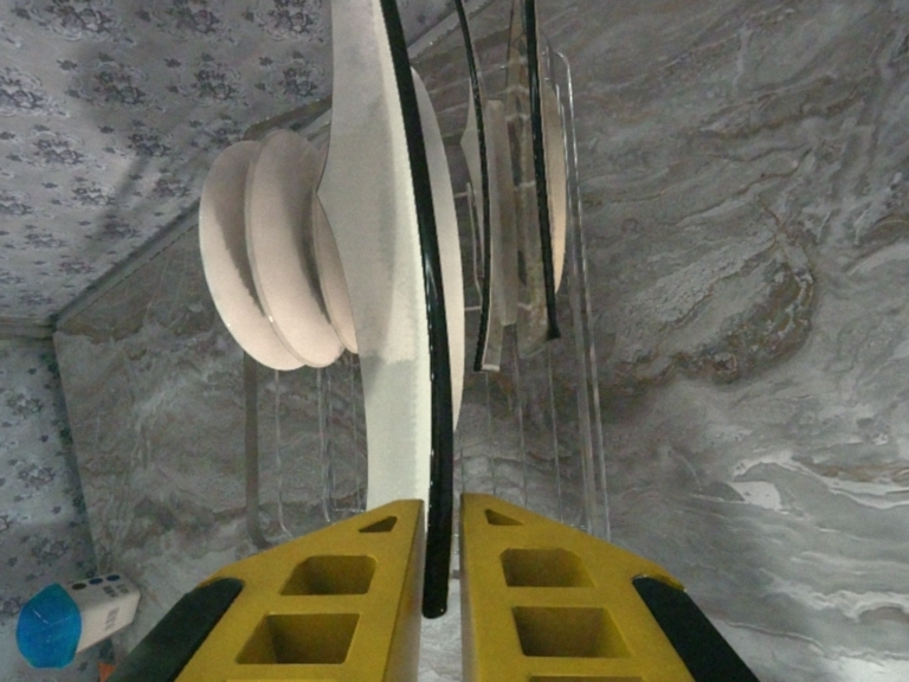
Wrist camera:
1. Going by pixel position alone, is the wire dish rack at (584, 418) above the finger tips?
yes
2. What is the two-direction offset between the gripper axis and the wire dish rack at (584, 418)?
9.1 centimetres to the right, then 13.3 centimetres down
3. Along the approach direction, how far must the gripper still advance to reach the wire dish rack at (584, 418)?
approx. 21.3 centimetres
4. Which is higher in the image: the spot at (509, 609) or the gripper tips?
the gripper tips
